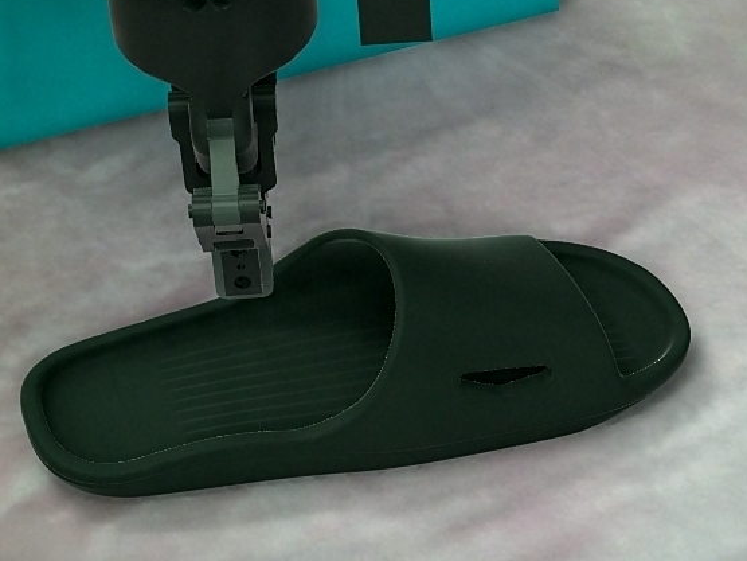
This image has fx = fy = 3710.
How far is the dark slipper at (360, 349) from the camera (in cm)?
154.6
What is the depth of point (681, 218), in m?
1.63
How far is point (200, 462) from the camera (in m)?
1.47
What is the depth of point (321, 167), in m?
1.64
